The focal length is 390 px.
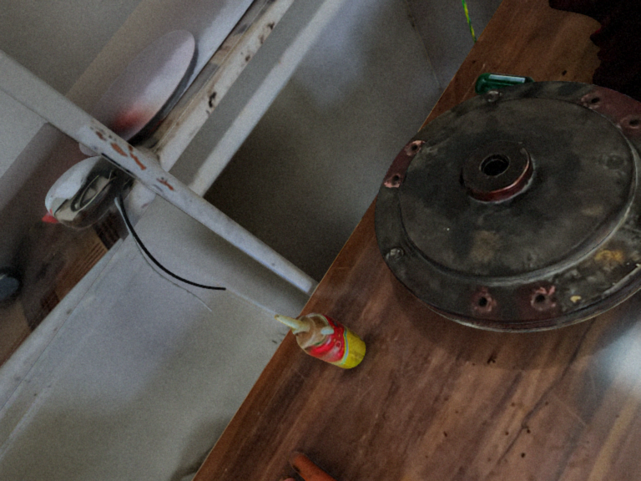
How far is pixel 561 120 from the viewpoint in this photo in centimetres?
28.5

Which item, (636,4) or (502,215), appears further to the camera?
(636,4)

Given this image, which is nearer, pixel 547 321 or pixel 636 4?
pixel 547 321

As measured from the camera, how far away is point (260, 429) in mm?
392

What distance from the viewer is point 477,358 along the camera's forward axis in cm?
31.9

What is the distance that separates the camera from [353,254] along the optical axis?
43.3 cm

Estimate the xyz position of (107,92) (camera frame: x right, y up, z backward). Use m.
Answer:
(-0.208, 0.144, -0.381)

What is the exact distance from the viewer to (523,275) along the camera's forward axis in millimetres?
253

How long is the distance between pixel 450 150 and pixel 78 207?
0.29 metres

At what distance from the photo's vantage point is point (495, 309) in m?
0.26

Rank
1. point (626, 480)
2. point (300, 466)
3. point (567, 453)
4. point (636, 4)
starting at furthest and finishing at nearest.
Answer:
point (636, 4), point (300, 466), point (567, 453), point (626, 480)

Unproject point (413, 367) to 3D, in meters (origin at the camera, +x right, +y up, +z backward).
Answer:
(0.081, -0.111, -0.342)

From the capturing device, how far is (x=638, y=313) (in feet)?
0.91

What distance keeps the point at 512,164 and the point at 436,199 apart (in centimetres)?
5.9

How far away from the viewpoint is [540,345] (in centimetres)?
30.0

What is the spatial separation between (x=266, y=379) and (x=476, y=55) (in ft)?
1.48

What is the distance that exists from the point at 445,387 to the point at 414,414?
0.03 metres
